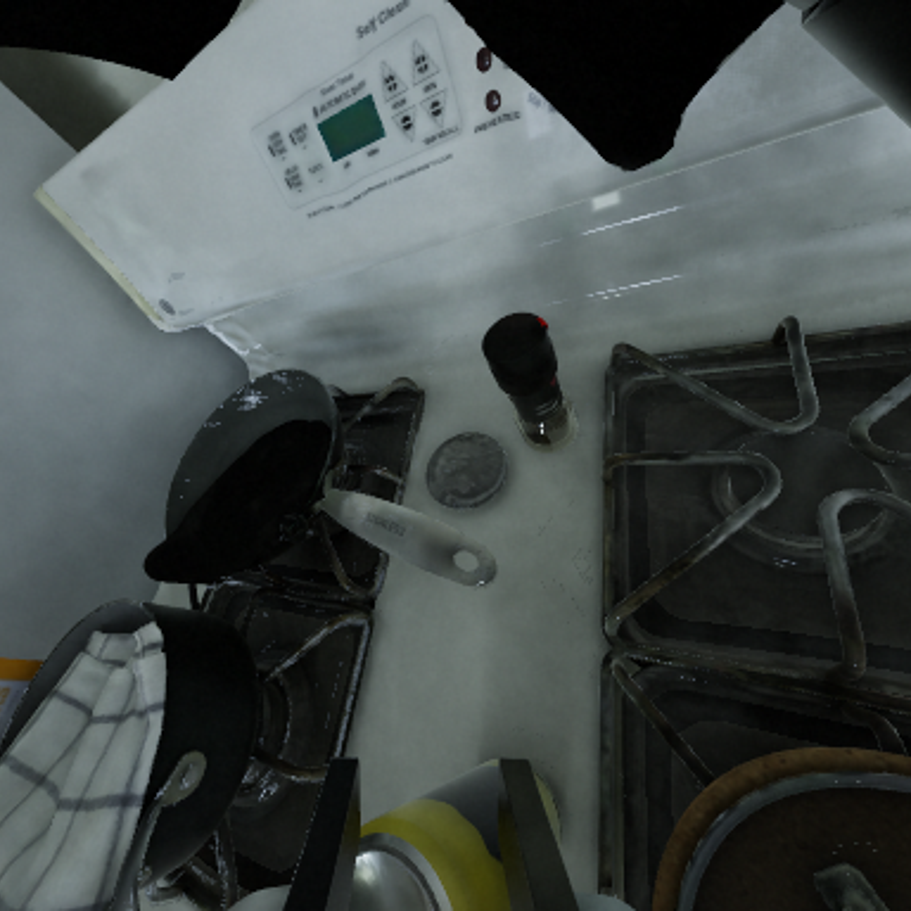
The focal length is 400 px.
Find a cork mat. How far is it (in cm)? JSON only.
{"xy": [724, 786], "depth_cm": 16.6}
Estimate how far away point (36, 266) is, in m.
0.391
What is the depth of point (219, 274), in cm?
37.4
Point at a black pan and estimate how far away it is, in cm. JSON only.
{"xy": [226, 703], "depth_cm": 25.9}
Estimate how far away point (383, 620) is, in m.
0.323
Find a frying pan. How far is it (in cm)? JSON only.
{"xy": [202, 468], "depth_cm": 42.5}
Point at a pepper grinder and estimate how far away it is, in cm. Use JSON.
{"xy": [544, 418], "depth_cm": 28.6}
